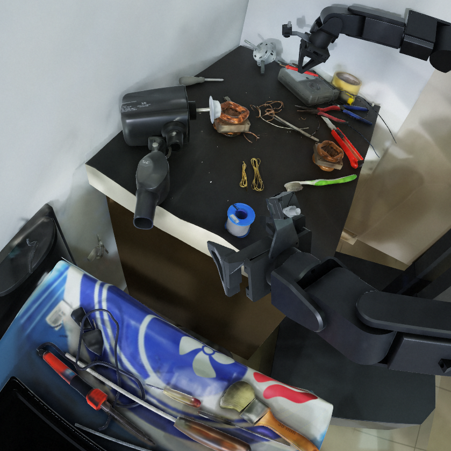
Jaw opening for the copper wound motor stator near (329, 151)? roughly 73 mm
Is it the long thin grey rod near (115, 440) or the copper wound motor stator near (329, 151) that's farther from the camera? the copper wound motor stator
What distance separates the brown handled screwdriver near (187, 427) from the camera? roughly 396 mm
